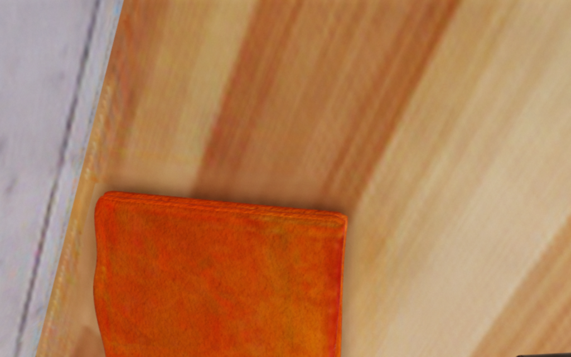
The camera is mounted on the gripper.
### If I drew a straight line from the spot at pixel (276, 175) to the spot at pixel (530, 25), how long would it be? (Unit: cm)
Around 9.8 cm.

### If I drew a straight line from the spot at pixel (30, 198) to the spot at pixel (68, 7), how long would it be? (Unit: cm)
Around 7.6 cm.

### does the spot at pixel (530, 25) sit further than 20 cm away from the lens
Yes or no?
No.

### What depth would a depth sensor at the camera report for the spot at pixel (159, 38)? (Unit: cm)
Around 18.7 cm.

